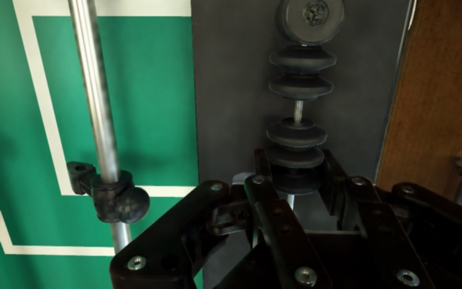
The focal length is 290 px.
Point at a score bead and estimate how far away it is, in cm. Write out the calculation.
Position in the image: (310, 55)
Edges: (269, 59), (336, 59)
Size in the image = 336 - 269 = 67 px
Real size ≈ 3.0 cm
Depth = focal length × real size / size in the image = 290 × 3.0 / 67 = 13.0 cm
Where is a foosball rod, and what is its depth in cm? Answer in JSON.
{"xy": [119, 194], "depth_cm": 22.5}
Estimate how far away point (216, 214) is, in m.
0.121
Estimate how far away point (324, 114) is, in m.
0.170
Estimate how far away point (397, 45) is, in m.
0.155
